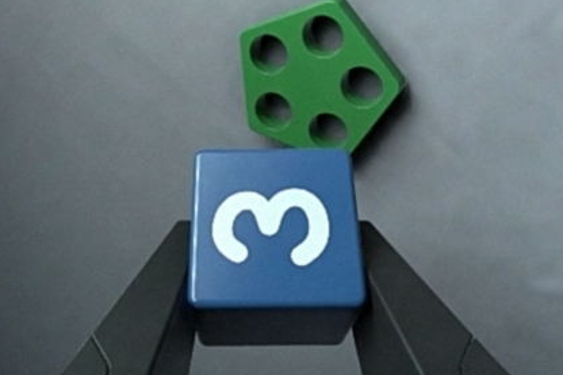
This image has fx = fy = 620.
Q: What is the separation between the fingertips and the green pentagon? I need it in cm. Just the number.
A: 8
